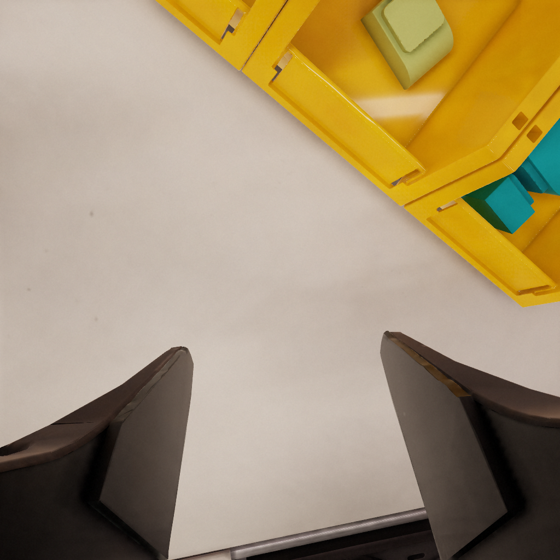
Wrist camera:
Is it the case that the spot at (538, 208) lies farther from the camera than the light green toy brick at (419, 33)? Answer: yes
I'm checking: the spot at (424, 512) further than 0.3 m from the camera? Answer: yes
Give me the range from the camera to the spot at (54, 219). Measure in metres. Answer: around 0.261 m
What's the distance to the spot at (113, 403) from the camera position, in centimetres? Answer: around 9.8 cm
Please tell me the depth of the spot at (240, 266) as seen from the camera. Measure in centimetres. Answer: around 28.9 cm
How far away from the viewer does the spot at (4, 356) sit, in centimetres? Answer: around 28.3 cm
